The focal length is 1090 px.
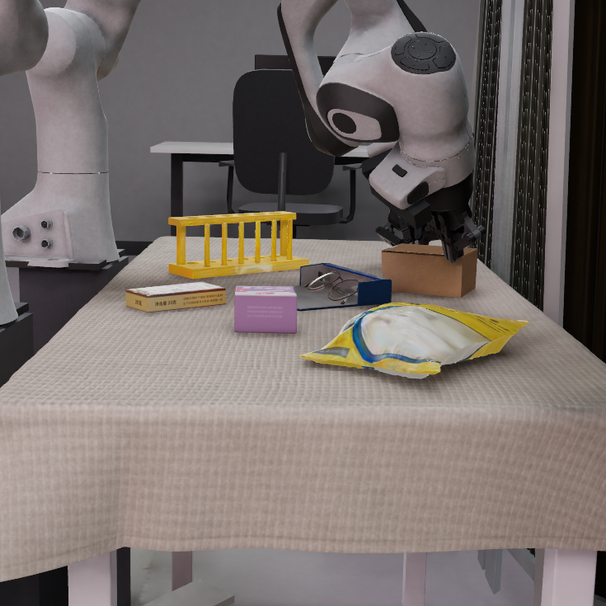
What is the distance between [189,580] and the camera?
2.113 m

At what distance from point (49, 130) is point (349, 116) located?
0.604 meters

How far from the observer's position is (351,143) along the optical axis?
1.734 metres

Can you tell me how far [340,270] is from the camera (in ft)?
4.957

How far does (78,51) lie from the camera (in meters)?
1.596

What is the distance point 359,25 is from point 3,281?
0.521 meters

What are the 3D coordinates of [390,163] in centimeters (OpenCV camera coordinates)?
(10.6, -16.8, 131.4)

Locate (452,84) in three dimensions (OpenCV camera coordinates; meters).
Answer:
(0.166, -0.242, 1.207)

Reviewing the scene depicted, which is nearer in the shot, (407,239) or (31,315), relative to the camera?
(31,315)

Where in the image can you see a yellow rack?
(284, 260)

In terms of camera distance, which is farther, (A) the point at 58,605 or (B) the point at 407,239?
(A) the point at 58,605

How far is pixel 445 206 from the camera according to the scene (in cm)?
134.4

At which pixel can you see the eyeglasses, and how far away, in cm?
(352, 286), 143.8 cm

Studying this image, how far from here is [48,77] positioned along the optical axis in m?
1.604

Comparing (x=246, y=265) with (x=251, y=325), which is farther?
(x=246, y=265)

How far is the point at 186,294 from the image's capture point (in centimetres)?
136.5

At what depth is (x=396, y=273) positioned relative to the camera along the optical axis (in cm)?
151.8

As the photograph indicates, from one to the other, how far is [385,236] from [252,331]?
0.494 m

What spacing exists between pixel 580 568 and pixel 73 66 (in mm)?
1025
